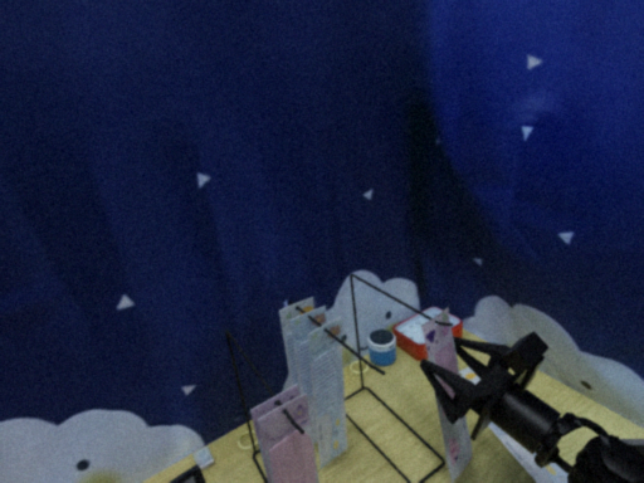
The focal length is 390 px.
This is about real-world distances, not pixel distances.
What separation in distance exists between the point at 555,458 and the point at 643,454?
8.5 centimetres

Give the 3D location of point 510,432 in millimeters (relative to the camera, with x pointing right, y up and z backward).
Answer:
(218, -221, -454)

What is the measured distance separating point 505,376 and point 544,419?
0.06 meters

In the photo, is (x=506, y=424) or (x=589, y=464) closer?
(x=589, y=464)

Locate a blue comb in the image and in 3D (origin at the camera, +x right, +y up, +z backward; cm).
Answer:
(327,414), at (0.9, -26.0, -58.8)

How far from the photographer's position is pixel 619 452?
396 mm

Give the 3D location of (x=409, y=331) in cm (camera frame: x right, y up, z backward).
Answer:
(20.2, -20.7, -90.3)

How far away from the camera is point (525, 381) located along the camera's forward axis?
435 millimetres

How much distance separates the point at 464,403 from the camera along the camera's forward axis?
0.46 meters

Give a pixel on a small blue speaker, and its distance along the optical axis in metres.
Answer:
(386, 355), 0.837 metres

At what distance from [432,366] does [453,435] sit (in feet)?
0.46

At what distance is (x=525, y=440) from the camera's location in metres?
0.44

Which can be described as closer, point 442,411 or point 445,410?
point 445,410

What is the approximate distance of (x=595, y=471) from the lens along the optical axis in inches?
15.29

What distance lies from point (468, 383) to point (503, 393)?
39 mm

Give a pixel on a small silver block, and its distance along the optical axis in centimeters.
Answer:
(201, 454), 68.6 centimeters

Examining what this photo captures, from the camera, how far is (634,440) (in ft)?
1.37

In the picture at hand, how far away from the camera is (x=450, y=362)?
1.798 ft

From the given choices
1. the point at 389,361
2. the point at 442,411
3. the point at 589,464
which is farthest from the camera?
the point at 389,361

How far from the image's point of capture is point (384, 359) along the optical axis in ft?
2.76
